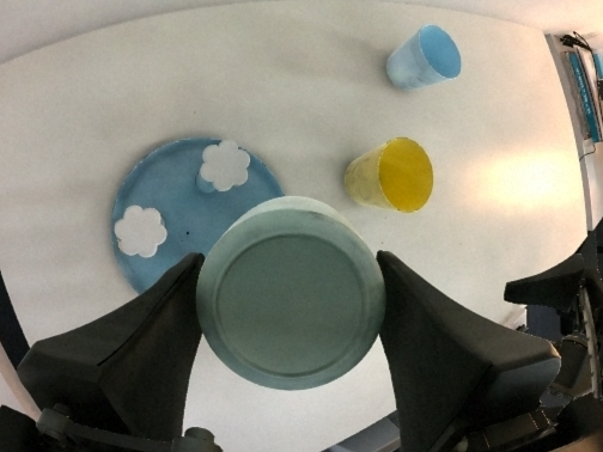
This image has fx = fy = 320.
Prompt: How far away from the viewer does the book at column 591, row 71 sit, in inches? Roughly is fine.
Response: 24 inches.

Prompt: What is the distance between the yellow cup at column 410, row 175 and the blue cup at column 427, row 55, measured point to point, in inches? Roughly is fine.
Response: 7 inches.

Prompt: Relative to the camera, is the blue cup at column 427, row 55 farther off than the green cup at column 275, row 293? Write 1 for yes and 0 for no.
Response: 1

